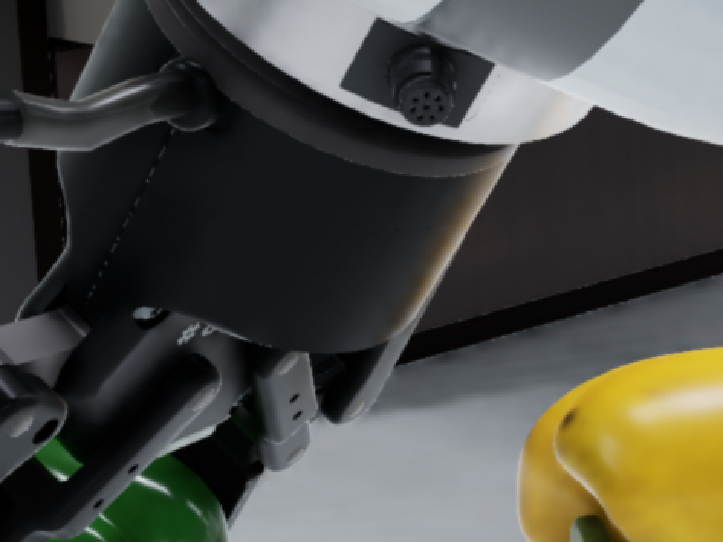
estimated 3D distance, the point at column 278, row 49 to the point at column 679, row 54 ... 12.1 centimetres
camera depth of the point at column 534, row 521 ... 60.3 centimetres
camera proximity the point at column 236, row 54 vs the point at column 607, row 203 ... the point at column 236, row 54
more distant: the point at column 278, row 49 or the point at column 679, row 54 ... the point at column 278, row 49
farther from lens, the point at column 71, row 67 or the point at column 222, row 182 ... the point at column 71, row 67
